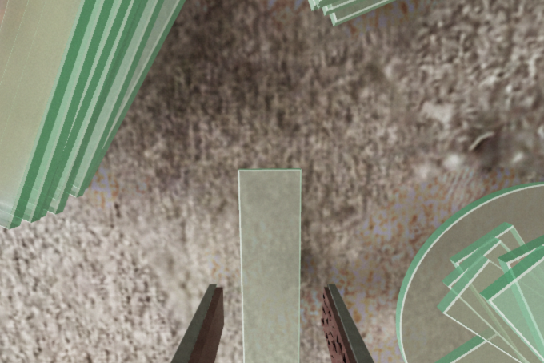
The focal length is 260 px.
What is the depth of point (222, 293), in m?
0.115
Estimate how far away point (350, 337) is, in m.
0.086
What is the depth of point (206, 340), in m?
0.088
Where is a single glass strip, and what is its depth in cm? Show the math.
Position in the image: (273, 334)
Edge pixels: (241, 280), (300, 280)
Apparent size = 300 − 241 = 59 px
Physical size ≈ 2.9 cm
Depth = focal length × physical size / apparent size = 260 × 2.9 / 59 = 12.8 cm
